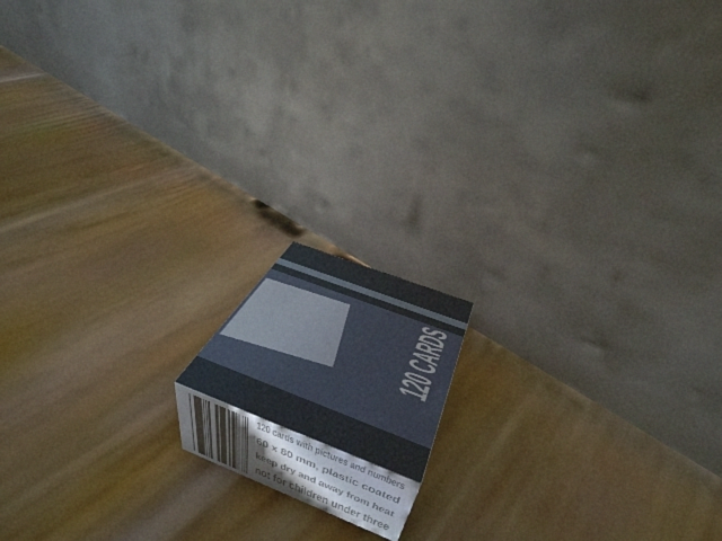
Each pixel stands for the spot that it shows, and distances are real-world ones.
[request] Calculate the distance from the spot at (188, 315) to the spot at (290, 9). No need to be exact. Say it as you would aloud.
[reply] Fourteen centimetres.
[request] Does the camera see the spot at (149, 124) at a greater distance than the spot at (188, 315)? True or false?
[reply] True.
[request] What's the camera's distance to the spot at (309, 419)? No need to be exact. Say it as you would aloud.
[reply] Fifteen centimetres.
